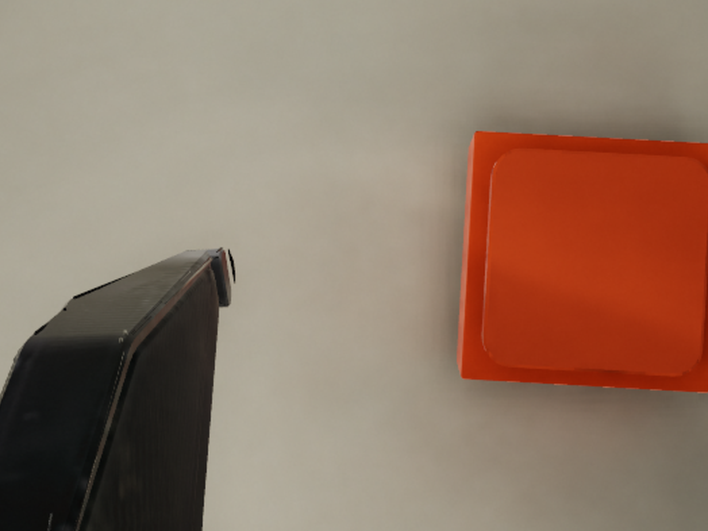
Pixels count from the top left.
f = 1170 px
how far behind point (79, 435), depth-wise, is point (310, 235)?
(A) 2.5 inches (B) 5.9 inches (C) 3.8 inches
(C) 3.8 inches
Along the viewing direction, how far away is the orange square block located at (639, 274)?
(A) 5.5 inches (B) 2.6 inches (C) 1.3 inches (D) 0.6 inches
(A) 5.5 inches
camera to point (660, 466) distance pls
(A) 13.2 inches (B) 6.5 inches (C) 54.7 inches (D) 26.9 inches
(B) 6.5 inches
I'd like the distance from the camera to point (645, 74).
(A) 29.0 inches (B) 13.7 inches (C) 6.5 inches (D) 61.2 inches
(C) 6.5 inches
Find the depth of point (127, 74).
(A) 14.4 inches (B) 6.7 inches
(B) 6.7 inches
